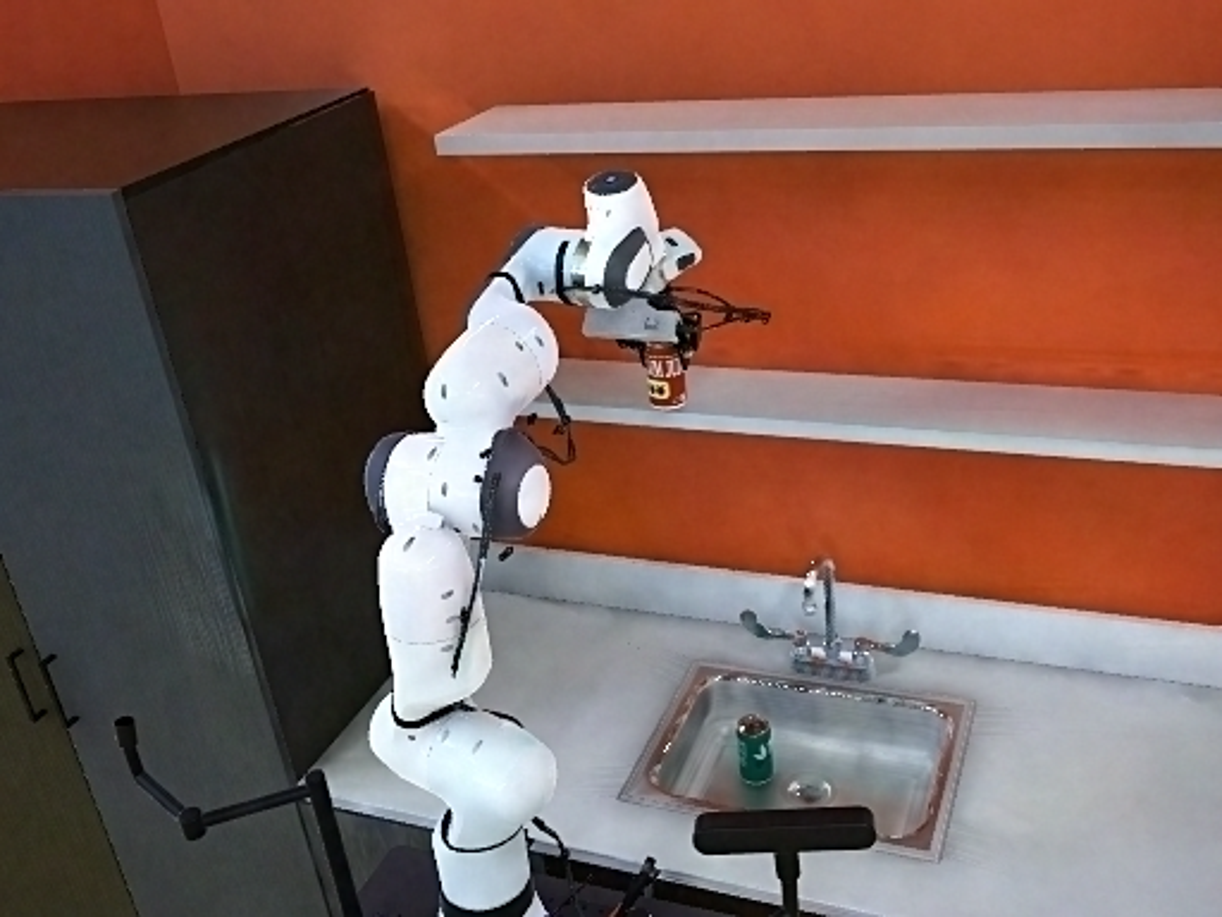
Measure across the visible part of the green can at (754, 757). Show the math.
Real size ≈ 11.2 cm
Edges: (751, 714), (757, 782)
Size in pixels = sqrt((757 - 751)^2 + (782 - 714)^2) = 68 px
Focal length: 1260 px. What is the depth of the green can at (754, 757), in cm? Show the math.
Distance = focal length * real size / size in pixels = 1260 * 11.2 / 68 = 207.5 cm
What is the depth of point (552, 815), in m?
1.91
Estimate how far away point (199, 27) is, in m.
2.18
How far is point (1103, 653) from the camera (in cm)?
205.1
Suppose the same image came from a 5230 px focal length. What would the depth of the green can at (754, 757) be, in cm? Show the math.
Distance = focal length * real size / size in pixels = 5230 * 11.2 / 68 = 861.4 cm
